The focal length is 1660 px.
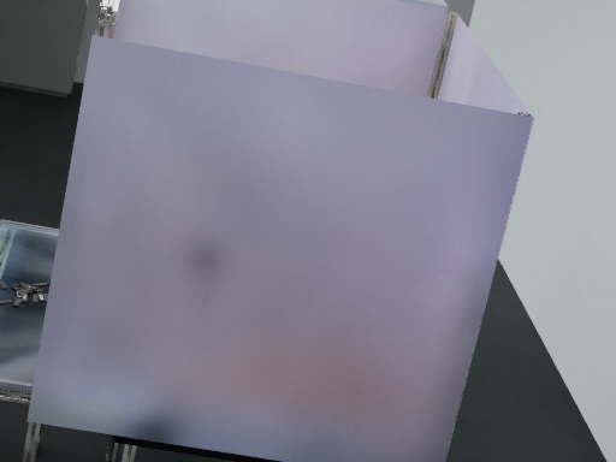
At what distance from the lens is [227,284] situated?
159.02 inches

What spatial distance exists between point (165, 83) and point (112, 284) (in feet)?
1.697

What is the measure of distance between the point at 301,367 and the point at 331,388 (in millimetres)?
95

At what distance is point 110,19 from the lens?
3.802 m

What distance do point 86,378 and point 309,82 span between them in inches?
36.40

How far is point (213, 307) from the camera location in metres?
4.056

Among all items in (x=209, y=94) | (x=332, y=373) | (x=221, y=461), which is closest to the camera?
(x=209, y=94)

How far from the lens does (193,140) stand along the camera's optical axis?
3.914 m

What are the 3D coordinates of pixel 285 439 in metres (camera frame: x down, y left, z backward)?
(0.527, 0.056, -4.187)

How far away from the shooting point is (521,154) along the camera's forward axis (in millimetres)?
3982

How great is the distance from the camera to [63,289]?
4.014 meters

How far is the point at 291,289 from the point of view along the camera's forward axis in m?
4.055

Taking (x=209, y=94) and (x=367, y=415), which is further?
(x=367, y=415)

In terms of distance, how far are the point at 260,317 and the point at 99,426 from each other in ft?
1.622

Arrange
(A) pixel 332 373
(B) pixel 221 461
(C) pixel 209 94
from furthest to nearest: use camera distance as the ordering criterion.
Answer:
(B) pixel 221 461
(A) pixel 332 373
(C) pixel 209 94

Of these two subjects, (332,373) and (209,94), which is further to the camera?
(332,373)

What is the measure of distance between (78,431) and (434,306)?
1.988m

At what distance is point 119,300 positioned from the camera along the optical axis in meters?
4.033

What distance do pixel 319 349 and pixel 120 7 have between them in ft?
4.860

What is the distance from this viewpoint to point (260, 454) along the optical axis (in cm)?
419.5

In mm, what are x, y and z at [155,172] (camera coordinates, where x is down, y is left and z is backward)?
(-138, 361, -3934)

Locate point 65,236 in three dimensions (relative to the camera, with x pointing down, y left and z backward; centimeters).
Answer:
(1.3, 58.0, -397.0)

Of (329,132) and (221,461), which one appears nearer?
(329,132)
